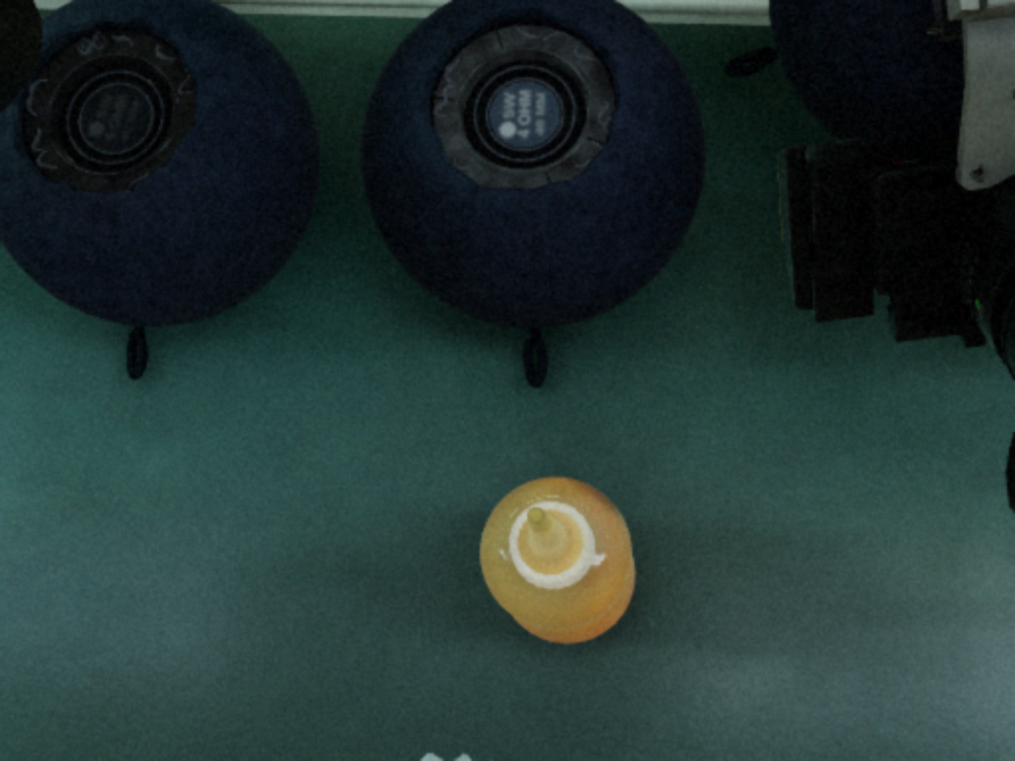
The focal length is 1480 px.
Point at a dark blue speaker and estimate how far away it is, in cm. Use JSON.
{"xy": [476, 117], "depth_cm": 52.5}
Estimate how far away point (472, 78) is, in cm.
52.6
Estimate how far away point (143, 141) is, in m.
0.536
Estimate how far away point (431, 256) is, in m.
0.530
